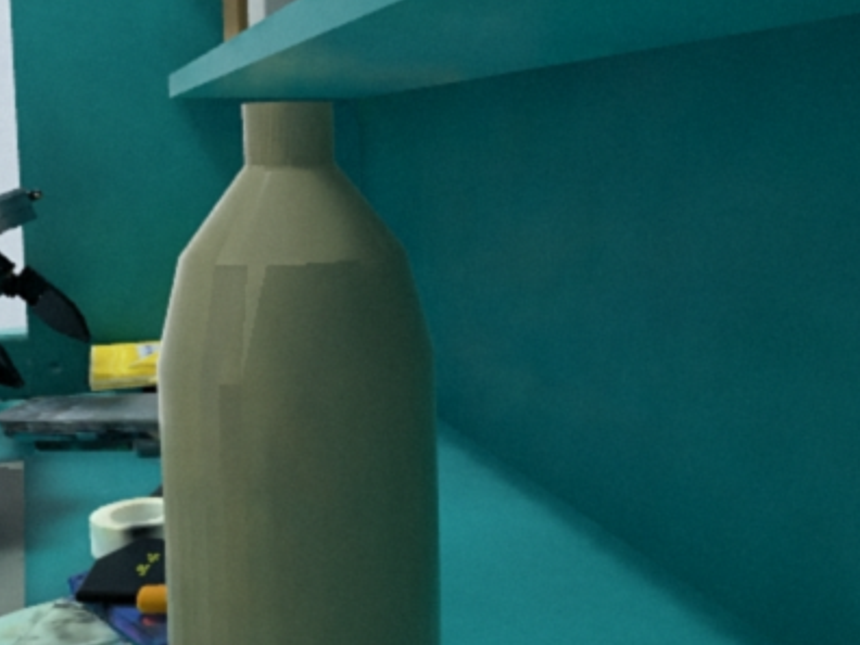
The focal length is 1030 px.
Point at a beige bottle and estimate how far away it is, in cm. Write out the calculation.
Location: (313, 496)
Endpoints: (163, 474), (438, 467)
Span in pixels = sqrt((438 - 163)^2 + (474 - 467)^2) = 275 px
True span ≈ 8.9 cm
Depth = focal length * true span / span in pixels = 1030 * 8.9 / 275 = 33.3 cm
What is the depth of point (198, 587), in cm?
32.2
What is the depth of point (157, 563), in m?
0.516
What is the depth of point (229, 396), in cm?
30.9
